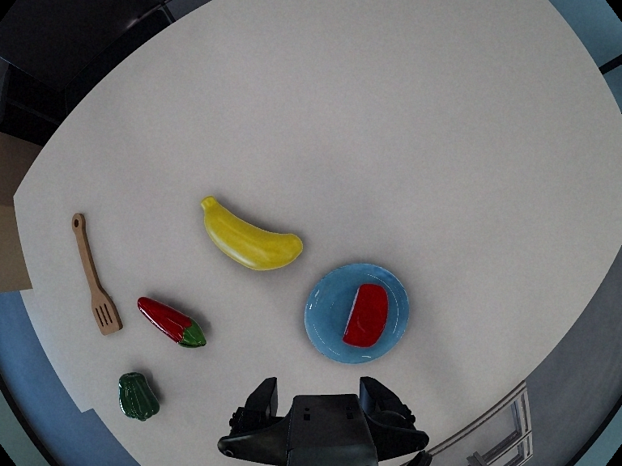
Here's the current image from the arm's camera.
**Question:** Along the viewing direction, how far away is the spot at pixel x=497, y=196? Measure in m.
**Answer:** approximately 0.226 m

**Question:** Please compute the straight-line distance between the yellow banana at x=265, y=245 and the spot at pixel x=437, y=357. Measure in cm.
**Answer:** approximately 20.6 cm

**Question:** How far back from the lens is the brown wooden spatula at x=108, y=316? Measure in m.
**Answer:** approximately 0.215 m

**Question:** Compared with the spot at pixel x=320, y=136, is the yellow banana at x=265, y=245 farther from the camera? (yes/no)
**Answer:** no

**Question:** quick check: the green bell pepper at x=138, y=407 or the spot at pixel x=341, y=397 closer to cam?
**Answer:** the spot at pixel x=341, y=397

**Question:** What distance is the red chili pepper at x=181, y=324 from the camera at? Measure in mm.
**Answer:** approximately 197 mm

